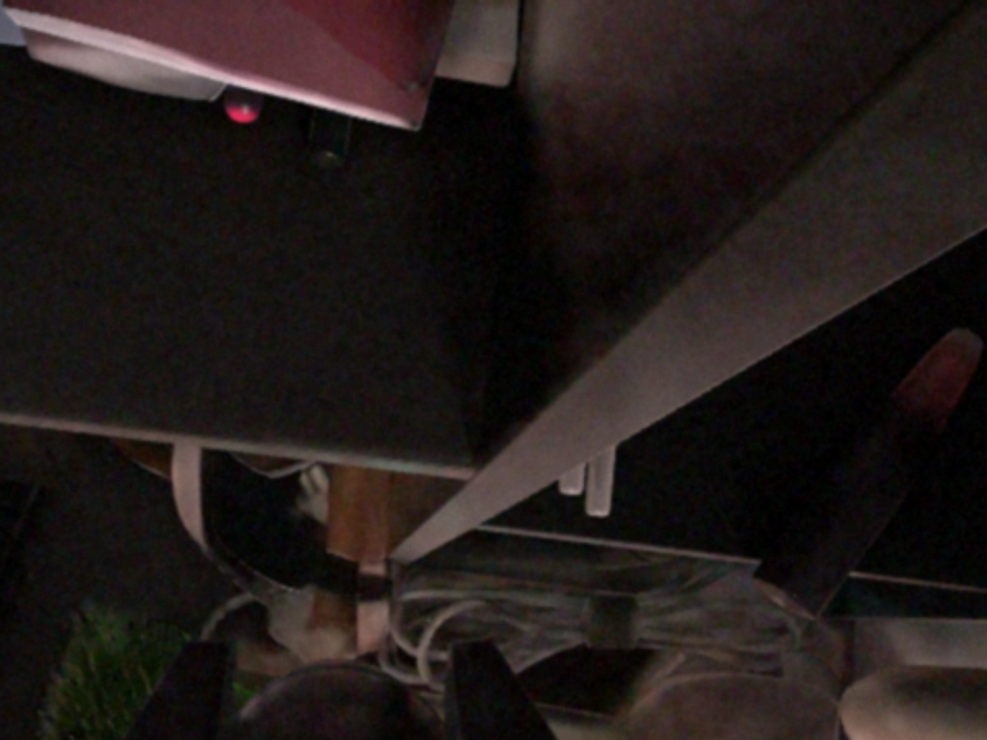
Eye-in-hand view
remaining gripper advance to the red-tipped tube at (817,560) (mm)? 197 millimetres
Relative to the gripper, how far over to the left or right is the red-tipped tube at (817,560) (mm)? Right 151 millimetres
